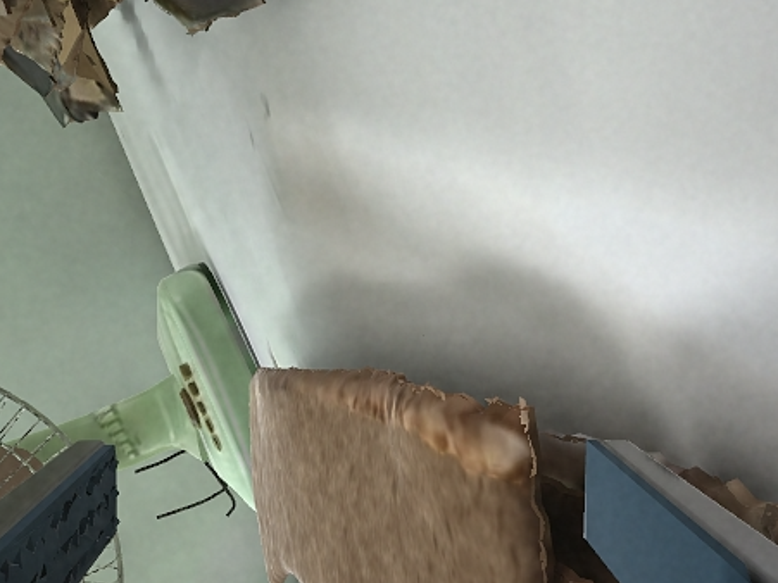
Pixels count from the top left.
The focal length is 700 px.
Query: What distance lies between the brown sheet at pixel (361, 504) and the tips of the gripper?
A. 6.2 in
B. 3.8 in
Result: B
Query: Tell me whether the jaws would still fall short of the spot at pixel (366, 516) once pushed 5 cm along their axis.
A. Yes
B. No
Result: A
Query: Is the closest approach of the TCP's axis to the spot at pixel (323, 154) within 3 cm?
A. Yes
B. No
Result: B
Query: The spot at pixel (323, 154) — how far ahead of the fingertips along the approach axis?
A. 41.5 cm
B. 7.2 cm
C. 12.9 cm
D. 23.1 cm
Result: C
